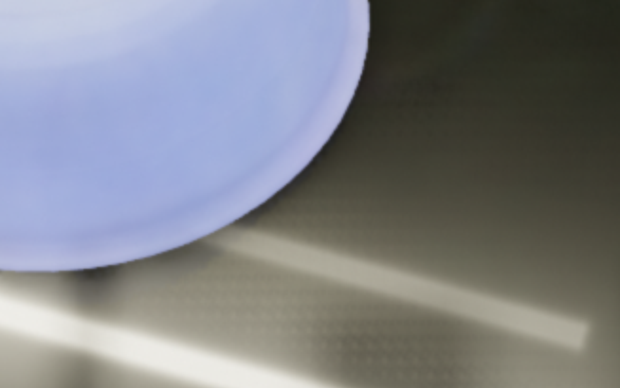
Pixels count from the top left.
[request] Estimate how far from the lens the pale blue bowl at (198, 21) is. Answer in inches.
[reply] approx. 11.1in
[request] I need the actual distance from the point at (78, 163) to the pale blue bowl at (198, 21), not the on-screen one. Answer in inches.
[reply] approx. 1.2in
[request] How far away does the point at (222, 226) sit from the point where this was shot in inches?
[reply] approx. 11.7in
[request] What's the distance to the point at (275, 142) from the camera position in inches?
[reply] approx. 11.9in
